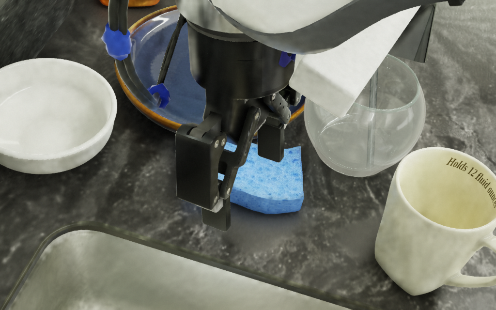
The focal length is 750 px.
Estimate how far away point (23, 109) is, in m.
0.76
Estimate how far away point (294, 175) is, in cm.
72.9
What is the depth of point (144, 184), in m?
0.73
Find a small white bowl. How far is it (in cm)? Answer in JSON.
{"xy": [53, 137], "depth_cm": 74.5}
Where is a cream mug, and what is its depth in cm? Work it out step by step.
Location: (413, 234)
Edges: (435, 147), (435, 289)
Size in pixels = 289 - 147 = 142 px
True size ≈ 12.5 cm
Distance = focal length × true size / size in pixels = 750 × 12.5 / 142 = 66.0 cm
